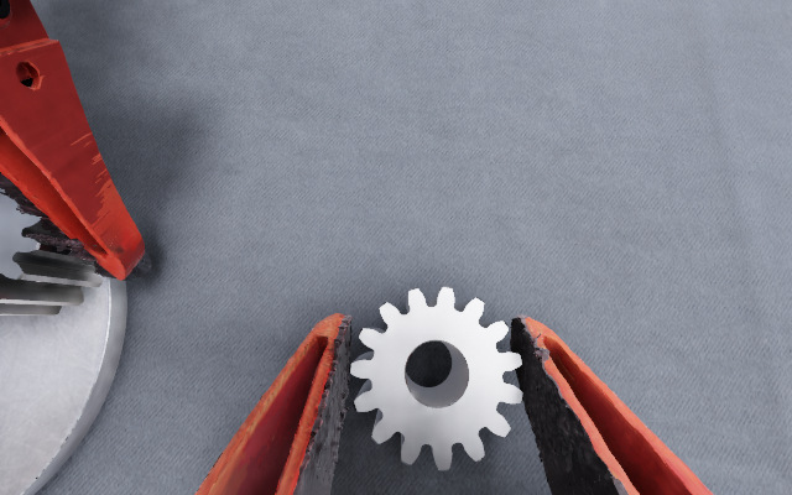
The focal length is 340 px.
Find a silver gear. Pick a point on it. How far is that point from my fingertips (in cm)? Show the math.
Where the fingertips would meet: pixel (430, 333), depth ≈ 9.9 cm
Silver gear: pixel (415, 411), depth ≈ 8.0 cm
Forward = object depth - fingertip depth = 8.0 - 9.9 = -1.9 cm
Right of the fingertips ≈ -0.5 cm
Down from the fingertips ≈ 1.4 cm
Distance = √(forward² + right² + down²) = √((-1.9)² + (-0.5)² + 1.4²) = 2.4 cm
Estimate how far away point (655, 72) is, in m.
0.141
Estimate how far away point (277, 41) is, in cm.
14.7
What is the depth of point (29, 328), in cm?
11.5
